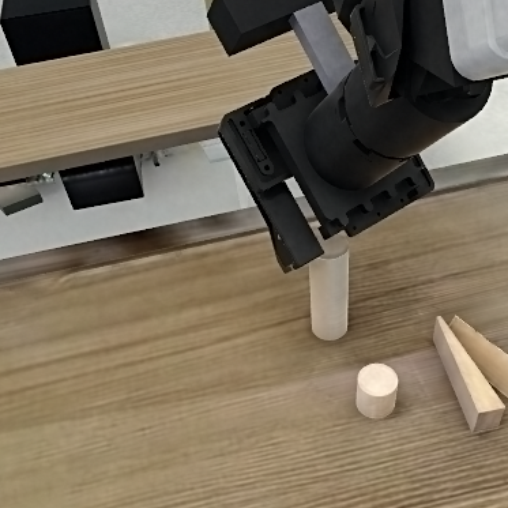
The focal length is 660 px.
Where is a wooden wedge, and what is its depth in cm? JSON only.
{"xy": [473, 387], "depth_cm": 46.2}
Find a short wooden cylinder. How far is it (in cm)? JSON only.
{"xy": [383, 388], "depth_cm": 46.3}
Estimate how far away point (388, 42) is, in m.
0.251
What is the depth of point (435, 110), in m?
0.304
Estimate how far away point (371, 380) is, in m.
0.468
